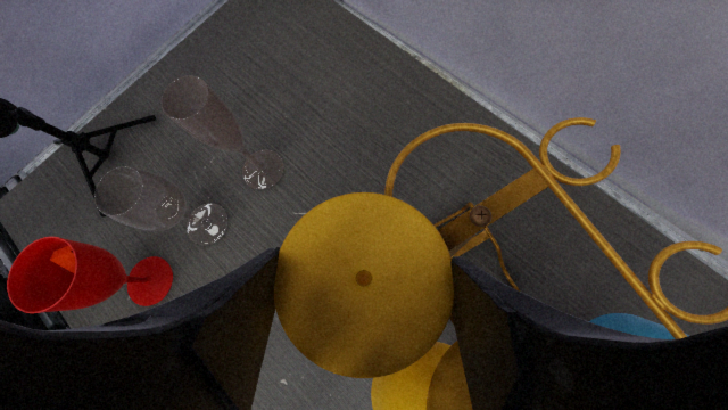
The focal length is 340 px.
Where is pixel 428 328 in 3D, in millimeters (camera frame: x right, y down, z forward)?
(25, 49, 133)

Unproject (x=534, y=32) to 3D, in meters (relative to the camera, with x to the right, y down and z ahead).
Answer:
(0.209, -0.212, 0.413)

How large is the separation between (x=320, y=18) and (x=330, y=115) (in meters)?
0.205

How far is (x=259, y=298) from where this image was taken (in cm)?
12.1

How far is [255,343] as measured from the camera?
0.387 ft

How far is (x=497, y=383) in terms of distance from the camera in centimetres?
9.5

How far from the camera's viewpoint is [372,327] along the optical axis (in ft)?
0.444

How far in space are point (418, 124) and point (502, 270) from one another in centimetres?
25.9

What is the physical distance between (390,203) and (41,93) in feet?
2.585

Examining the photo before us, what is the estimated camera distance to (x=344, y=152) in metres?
0.551

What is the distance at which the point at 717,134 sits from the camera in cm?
35.2

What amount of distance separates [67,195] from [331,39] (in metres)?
0.541

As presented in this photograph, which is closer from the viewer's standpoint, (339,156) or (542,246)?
(542,246)

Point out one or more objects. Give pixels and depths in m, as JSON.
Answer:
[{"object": "black tripod", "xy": [76, 142], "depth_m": 0.529}, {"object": "gold wine glass rack", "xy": [482, 216], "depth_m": 0.165}, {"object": "clear wine glass", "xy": [211, 121], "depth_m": 0.368}, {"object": "red wine glass", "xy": [92, 279], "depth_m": 0.386}, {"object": "yellow wine glass", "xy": [349, 310], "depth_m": 0.138}]

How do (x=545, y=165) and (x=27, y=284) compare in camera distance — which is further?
(x=27, y=284)

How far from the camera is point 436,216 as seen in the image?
0.506 m

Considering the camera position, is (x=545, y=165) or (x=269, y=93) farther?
(x=269, y=93)

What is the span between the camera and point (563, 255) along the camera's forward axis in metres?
0.472
